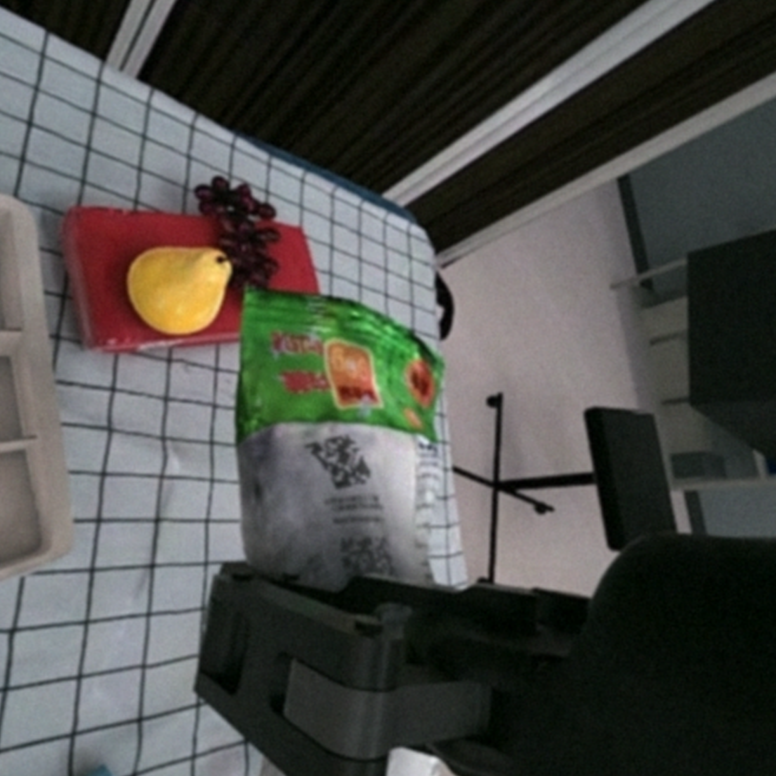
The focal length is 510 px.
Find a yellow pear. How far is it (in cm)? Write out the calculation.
Pixel: (176, 297)
Opposite edges: (128, 290), (223, 290)
Span in the image = 223 - 128 = 95 px
Real span ≈ 7.6 cm
Distance from the camera = focal length · real span / span in the image = 510 · 7.6 / 95 = 40.8 cm
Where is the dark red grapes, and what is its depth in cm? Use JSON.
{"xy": [242, 254], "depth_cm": 47.6}
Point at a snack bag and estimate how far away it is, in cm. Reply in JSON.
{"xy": [322, 372], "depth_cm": 19.4}
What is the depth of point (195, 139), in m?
0.56
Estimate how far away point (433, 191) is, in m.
1.05
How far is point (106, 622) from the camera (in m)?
0.41
